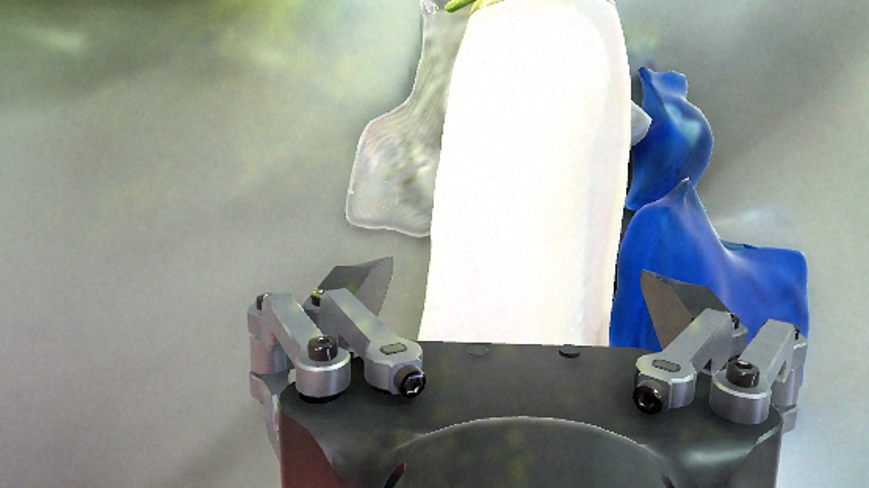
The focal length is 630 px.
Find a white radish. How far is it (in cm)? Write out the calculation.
Pixel: (572, 102)
Opposite edges: (446, 118), (629, 122)
Span in the image = √((629 − 446)² + (122 − 118)²) = 183 px
Physical span ≈ 6.7 cm
Distance = focal length × physical span / span in the image = 630 × 6.7 / 183 = 23.1 cm
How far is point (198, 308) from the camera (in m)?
0.23
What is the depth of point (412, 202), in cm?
26.9
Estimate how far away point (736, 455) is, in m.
0.10
